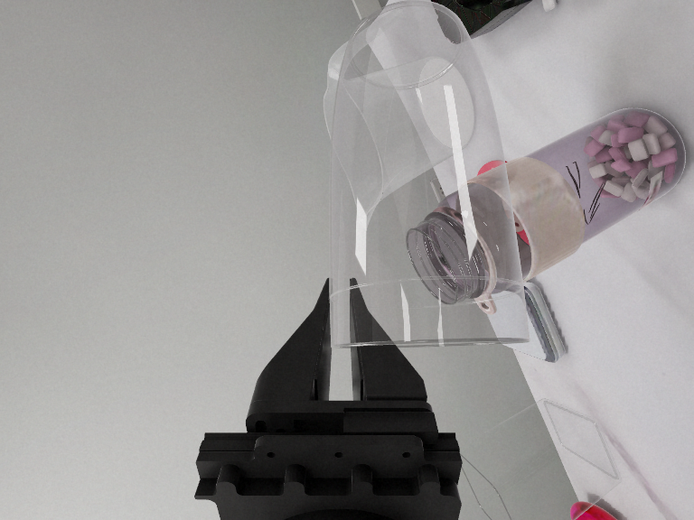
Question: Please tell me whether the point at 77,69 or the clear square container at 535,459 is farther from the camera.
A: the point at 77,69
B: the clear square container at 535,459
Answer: A

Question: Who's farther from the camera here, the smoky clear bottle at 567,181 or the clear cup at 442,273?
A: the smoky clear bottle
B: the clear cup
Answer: A

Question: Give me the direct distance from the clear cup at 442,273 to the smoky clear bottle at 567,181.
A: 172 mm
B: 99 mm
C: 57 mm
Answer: A

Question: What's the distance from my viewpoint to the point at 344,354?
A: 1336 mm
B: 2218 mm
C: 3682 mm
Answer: A

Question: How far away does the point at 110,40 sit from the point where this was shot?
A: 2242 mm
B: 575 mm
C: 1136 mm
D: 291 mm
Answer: C

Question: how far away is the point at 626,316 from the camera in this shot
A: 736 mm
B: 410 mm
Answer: B

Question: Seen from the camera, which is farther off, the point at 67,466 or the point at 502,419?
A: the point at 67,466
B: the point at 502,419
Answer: B

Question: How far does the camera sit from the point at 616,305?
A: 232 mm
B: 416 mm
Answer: B

